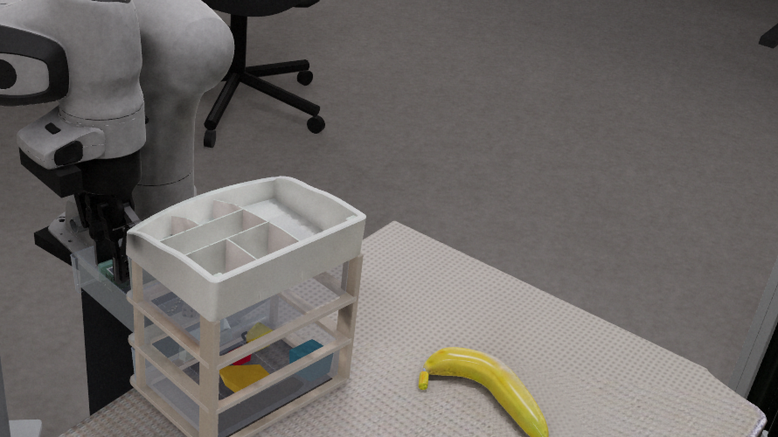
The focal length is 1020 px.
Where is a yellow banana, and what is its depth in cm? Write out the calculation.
Pixel: (452, 364)
Endpoints: (437, 350), (543, 415)
Size in the image = sqrt((543 - 437)^2 + (415 - 350)^2) = 124 px
Real size: about 15.7 cm
Depth = focal length * real size / size in the image = 1020 * 15.7 / 124 = 129.1 cm
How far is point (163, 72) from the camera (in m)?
1.151
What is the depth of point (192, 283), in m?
1.019
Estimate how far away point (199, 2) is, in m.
1.174
